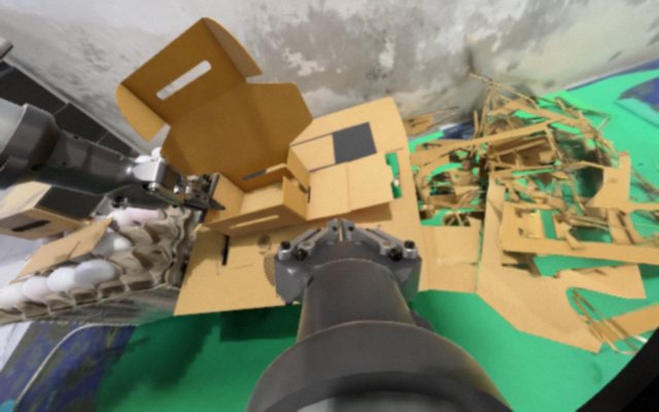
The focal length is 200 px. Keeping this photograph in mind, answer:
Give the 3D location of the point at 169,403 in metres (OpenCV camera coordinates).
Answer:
(-0.303, 0.374, 0.374)

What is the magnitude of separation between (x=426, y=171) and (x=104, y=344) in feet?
2.829

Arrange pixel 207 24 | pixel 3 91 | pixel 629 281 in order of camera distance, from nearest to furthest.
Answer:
pixel 207 24
pixel 629 281
pixel 3 91

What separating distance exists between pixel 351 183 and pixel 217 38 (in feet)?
0.696

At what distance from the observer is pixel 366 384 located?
37 mm

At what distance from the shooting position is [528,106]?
422mm

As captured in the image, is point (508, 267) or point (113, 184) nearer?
point (113, 184)

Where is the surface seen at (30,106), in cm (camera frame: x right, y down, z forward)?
(-23.4, -7.8, 15.4)

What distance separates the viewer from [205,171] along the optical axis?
0.326m

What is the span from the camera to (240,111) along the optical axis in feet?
0.819

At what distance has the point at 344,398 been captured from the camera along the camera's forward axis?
0.122ft

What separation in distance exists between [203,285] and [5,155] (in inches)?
9.00

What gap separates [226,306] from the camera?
0.274 metres

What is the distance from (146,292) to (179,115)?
0.938ft

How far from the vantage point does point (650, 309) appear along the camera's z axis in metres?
0.230

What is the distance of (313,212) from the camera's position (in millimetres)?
283

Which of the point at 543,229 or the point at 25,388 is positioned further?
the point at 25,388
